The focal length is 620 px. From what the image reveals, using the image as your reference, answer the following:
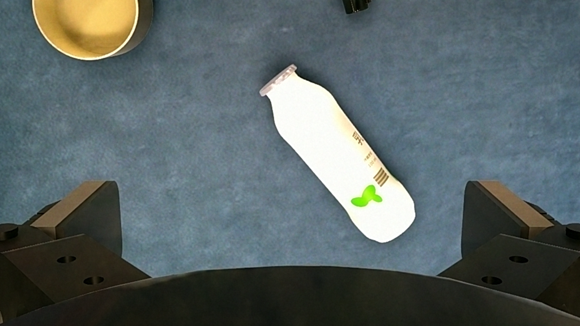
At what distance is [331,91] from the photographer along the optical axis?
0.383 m

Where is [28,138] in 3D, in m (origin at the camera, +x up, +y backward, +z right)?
(0.016, -0.391, -0.166)

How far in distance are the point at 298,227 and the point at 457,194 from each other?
105 mm

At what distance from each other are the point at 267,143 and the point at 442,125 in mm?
111

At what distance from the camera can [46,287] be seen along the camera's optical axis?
0.075 m

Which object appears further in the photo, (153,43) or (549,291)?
(153,43)

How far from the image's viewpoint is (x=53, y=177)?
39.7 cm

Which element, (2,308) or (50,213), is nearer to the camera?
(2,308)

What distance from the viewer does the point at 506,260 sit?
0.084 metres

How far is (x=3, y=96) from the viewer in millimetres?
384

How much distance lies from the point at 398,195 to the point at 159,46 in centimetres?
17.1

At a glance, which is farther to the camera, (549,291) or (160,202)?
(160,202)

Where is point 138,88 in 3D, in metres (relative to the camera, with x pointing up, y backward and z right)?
(0.047, -0.383, -0.094)

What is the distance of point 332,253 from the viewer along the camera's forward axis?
16.07 inches

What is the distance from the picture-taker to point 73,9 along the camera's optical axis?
0.366 m

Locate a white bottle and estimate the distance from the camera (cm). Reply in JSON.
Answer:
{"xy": [371, 213], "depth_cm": 36.2}

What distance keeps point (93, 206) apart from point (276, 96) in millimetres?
230

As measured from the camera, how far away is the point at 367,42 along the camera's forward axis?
1.232ft
